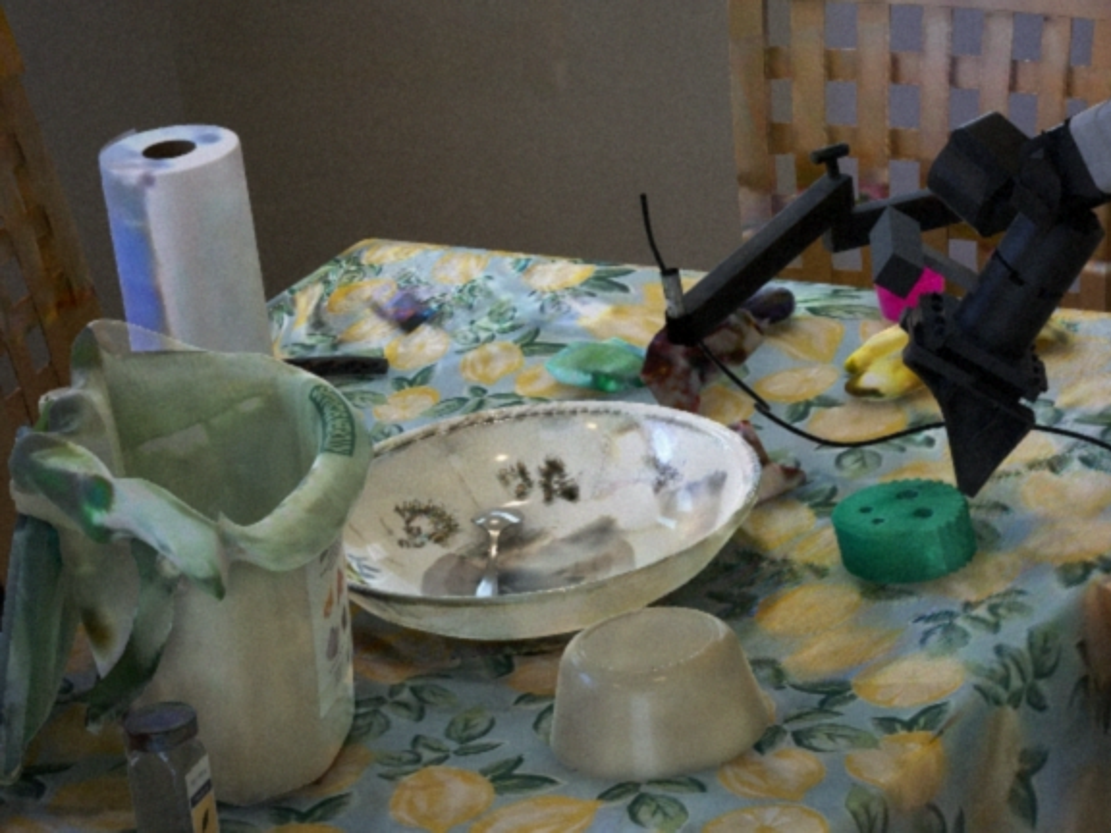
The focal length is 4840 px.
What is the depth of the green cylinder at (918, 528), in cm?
335.9
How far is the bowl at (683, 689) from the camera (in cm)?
317.2
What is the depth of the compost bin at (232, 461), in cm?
324.1
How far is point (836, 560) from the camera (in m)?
3.412
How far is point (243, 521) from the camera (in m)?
3.310
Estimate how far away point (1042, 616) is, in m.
3.289
